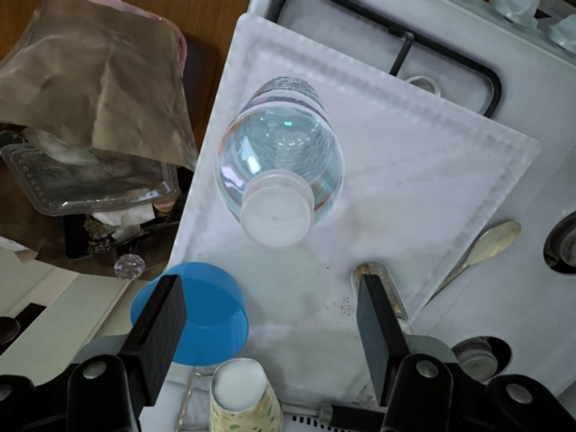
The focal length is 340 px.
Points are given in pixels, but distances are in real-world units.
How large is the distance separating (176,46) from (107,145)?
270 mm

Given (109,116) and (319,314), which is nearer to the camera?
(319,314)

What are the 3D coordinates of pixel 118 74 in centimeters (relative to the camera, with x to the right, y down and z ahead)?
(-24.0, -20.1, 48.7)

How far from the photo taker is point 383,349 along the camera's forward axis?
9.4cm

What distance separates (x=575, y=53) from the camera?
0.34 m

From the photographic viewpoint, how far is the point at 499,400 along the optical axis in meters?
0.07

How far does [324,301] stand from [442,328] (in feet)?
0.72

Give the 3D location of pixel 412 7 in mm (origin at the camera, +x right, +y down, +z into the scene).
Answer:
(108, -181, 298)

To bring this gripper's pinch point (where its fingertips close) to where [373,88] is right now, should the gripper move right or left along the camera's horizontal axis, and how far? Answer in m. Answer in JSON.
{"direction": "right", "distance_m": 0.078}

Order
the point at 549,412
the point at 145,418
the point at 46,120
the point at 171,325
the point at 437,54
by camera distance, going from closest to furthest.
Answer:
the point at 549,412 → the point at 171,325 → the point at 437,54 → the point at 46,120 → the point at 145,418

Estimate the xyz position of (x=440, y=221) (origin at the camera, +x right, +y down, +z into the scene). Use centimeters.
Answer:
(15.2, 0.5, 34.1)

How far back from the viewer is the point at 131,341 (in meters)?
0.09

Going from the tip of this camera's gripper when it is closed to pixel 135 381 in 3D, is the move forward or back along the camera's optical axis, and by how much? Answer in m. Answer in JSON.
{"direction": "back", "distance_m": 0.042}

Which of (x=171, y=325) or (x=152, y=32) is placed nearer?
(x=171, y=325)

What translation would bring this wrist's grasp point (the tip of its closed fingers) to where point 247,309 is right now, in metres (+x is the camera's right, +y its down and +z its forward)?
(-0.040, 0.081, 0.264)

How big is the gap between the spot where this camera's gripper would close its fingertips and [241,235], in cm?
22.4

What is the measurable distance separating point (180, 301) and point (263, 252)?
239 millimetres

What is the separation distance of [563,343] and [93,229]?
769 mm

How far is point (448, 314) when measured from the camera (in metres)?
0.48

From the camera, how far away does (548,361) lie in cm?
52.0

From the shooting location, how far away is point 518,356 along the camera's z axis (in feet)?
1.70

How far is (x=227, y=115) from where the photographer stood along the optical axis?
0.30 m

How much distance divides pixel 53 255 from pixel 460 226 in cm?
58.9

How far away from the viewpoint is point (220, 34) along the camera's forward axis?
44.47 inches

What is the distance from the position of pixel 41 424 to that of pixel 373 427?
1.595 feet

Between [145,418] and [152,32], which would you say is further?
[152,32]

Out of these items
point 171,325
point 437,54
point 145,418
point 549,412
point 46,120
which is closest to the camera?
point 549,412
